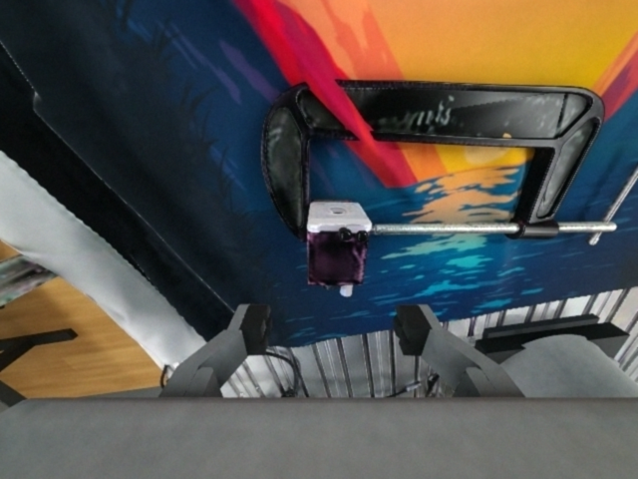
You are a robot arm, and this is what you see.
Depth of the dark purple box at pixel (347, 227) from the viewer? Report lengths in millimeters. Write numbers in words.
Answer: one hundred thirty-nine millimetres
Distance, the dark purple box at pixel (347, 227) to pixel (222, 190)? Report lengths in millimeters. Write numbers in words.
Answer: one hundred forty-seven millimetres
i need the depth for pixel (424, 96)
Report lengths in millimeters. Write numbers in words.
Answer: one hundred sixty-nine millimetres
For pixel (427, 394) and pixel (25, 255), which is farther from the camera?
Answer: pixel (427, 394)
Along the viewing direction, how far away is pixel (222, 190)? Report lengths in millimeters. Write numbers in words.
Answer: two hundred fifteen millimetres
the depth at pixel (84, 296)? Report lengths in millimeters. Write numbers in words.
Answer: one thousand two hundred twenty-two millimetres
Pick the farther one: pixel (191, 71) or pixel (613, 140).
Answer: pixel (613, 140)
